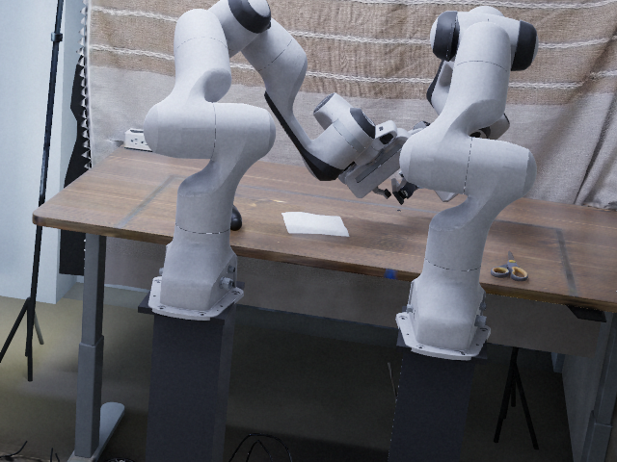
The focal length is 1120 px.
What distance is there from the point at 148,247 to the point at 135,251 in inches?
1.79

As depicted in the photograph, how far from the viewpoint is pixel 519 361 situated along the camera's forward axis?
4.219 meters

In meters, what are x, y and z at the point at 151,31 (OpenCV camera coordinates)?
(-0.444, -0.566, 3.173)

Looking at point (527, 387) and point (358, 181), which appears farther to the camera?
point (527, 387)

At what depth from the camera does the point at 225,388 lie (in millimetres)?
2364

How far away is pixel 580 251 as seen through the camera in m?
2.776

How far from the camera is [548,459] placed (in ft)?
11.595

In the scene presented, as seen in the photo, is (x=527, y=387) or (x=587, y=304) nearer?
(x=587, y=304)

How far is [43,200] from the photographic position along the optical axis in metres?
3.463

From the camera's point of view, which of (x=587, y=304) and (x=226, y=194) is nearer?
(x=226, y=194)

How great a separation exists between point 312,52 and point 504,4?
1.775 feet

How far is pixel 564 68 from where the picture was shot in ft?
10.024

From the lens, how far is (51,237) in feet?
13.748

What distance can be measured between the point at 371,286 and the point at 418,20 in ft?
2.612

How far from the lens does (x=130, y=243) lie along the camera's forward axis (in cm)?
340.9

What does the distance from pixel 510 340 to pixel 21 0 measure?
205.3 cm

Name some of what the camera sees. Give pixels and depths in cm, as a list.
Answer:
- scissors (509, 267): 257.6 cm
- white square sheet (301, 224): 274.4 cm

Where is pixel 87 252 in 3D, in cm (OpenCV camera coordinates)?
(-59.4, 5.8, 300.8)
